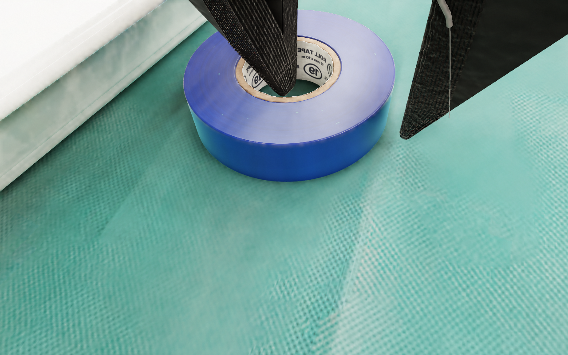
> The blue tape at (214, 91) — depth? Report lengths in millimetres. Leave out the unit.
134
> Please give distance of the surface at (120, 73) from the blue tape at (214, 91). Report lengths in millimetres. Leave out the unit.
48
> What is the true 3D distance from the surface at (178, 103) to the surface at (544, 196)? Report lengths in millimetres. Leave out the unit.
135
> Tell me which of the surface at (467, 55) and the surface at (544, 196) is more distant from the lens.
surface at (544, 196)
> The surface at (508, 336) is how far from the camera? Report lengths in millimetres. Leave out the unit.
99
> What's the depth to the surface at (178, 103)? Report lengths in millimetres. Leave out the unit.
161
